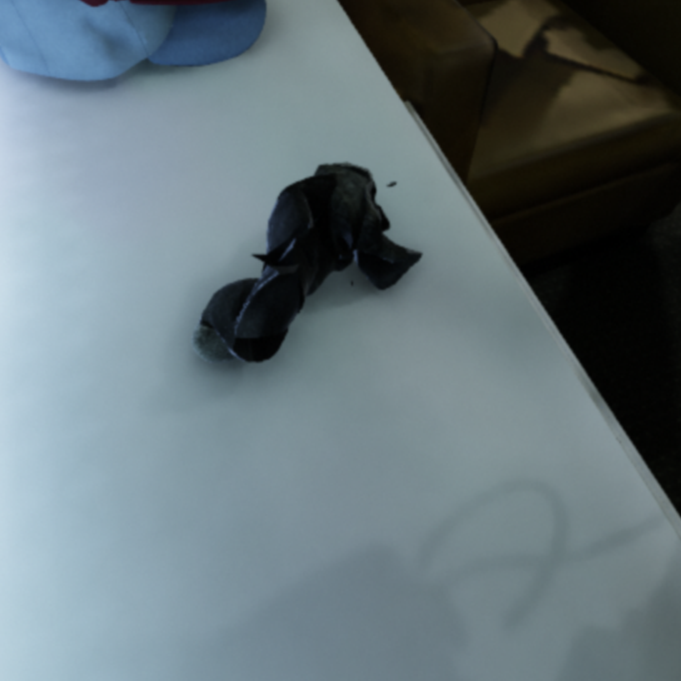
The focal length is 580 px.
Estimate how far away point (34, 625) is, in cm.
26.4
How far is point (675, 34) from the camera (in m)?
1.144
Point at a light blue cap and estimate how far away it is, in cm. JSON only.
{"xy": [75, 39], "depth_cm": 47.6}
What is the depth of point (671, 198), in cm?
134.9
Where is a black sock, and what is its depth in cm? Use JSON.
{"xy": [333, 222], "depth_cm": 36.2}
